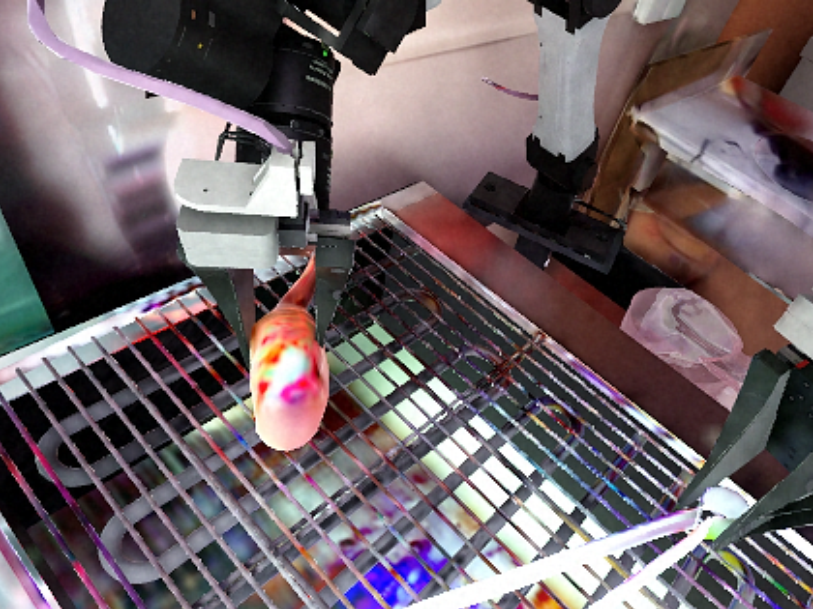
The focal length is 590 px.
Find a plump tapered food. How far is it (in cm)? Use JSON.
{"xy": [291, 416], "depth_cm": 36.4}
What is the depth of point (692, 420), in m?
0.538
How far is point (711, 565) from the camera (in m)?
0.548
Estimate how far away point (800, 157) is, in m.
1.419
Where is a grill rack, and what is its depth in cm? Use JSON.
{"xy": [148, 308], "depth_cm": 47.9}
